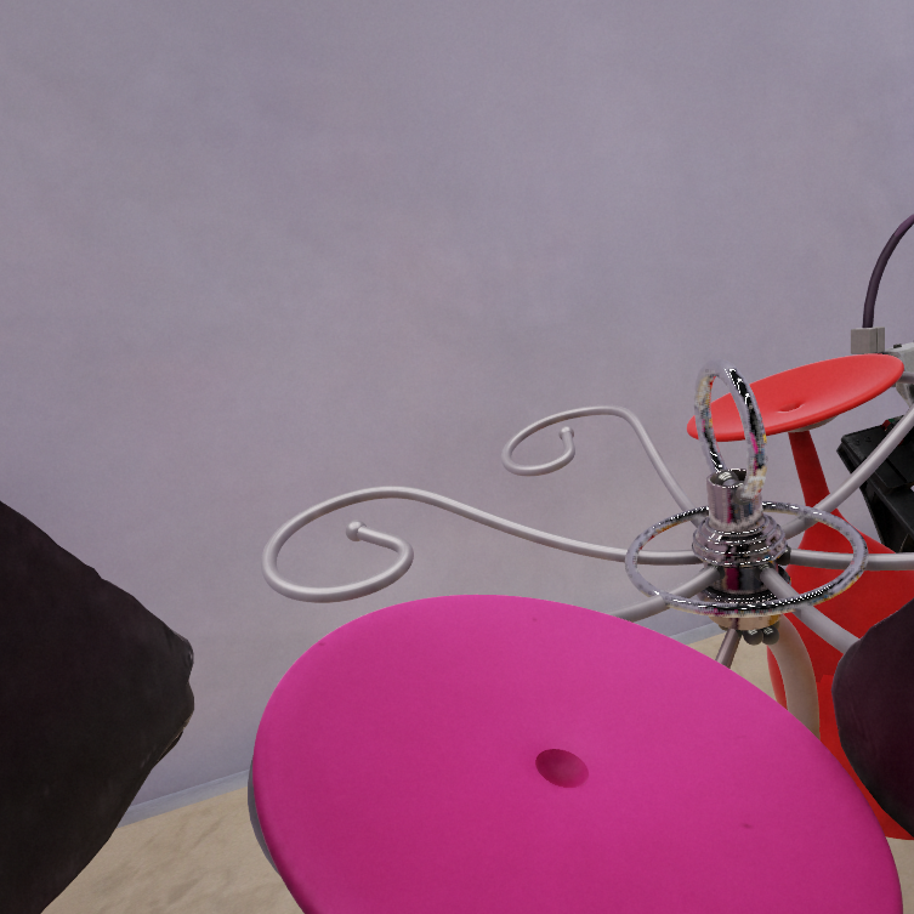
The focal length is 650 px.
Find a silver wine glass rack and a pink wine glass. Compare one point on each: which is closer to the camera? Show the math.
Silver wine glass rack: pixel (755, 613), depth: about 14.0 cm
Pink wine glass: pixel (531, 875), depth: about 6.5 cm
Compare the depths: 6.5 < 14.0
Closer: pink wine glass
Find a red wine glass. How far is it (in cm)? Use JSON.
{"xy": [827, 391], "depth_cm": 23.9}
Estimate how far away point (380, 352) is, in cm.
56.5
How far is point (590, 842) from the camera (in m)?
0.071
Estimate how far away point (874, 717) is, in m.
0.082
